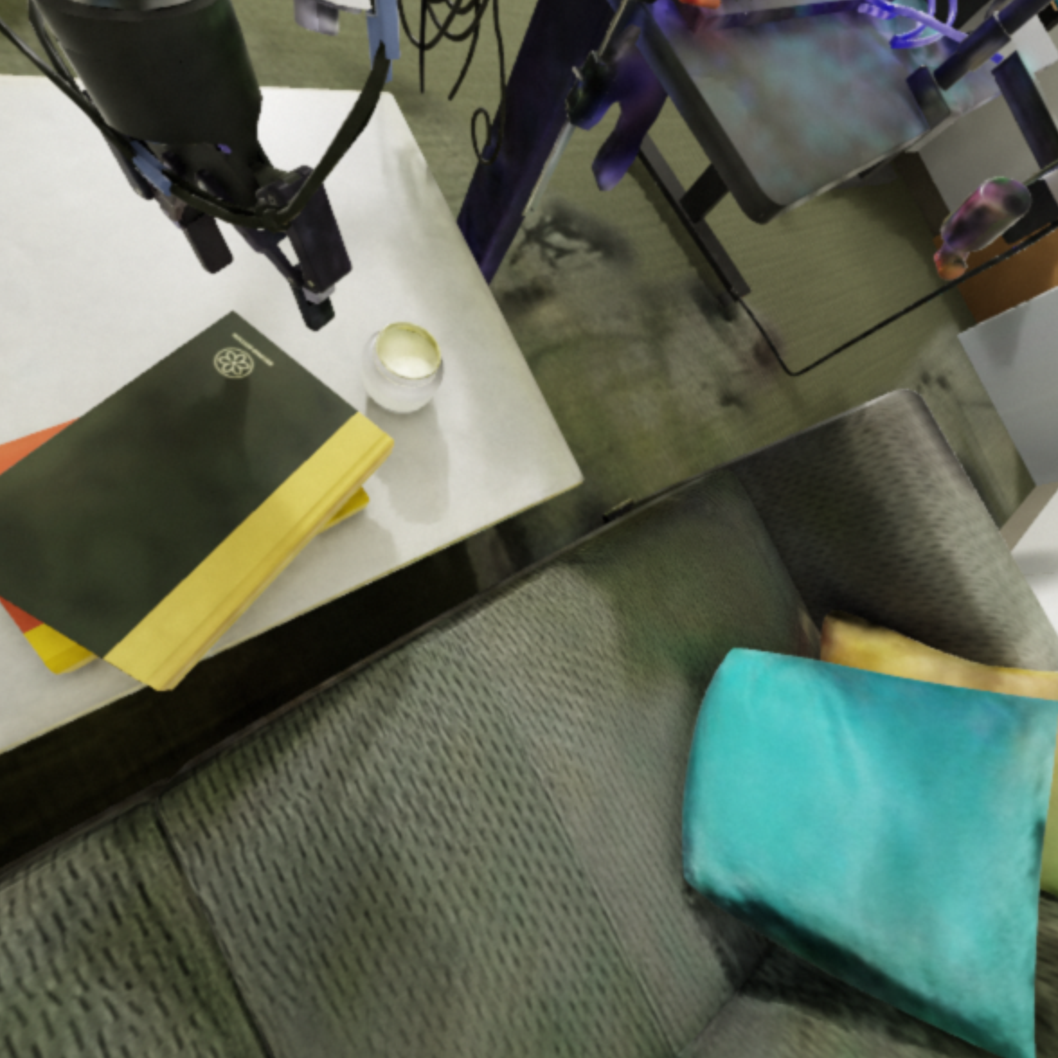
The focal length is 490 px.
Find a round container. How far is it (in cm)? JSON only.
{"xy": [418, 360], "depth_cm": 48.2}
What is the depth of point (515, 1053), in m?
0.465
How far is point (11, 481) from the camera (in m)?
0.310
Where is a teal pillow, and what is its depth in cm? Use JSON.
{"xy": [898, 904], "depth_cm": 43.9}
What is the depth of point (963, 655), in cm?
64.1
